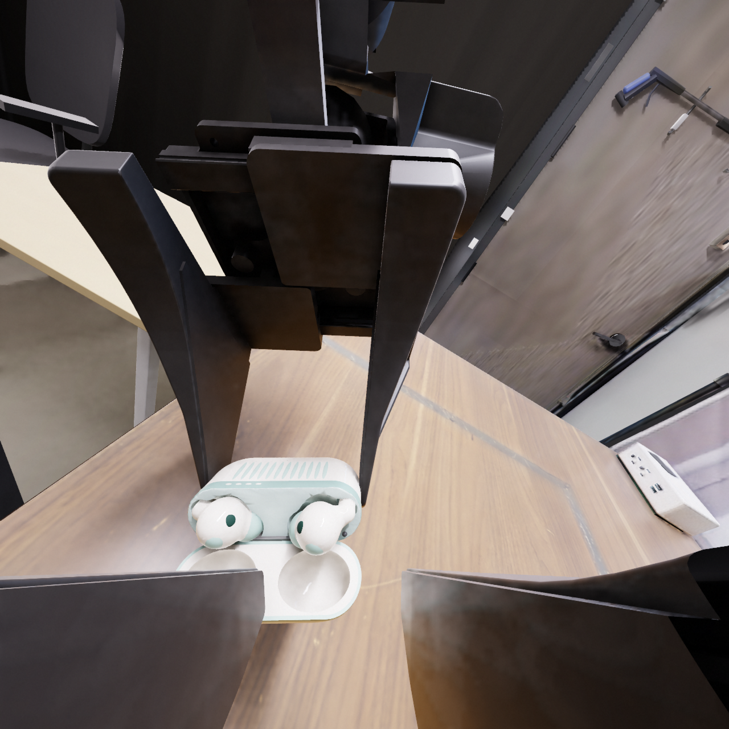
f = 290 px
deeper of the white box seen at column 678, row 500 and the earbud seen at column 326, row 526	white box
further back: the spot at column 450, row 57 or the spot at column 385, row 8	spot at column 450, row 57
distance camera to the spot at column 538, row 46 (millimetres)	1116
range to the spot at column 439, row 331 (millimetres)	1807
